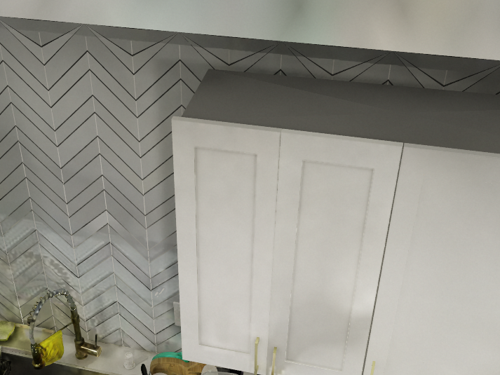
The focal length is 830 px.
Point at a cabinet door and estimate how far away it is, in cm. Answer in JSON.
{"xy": [237, 224], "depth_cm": 234.4}
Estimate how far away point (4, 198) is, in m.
3.02
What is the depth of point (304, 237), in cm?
230.2
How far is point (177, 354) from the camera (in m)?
3.02
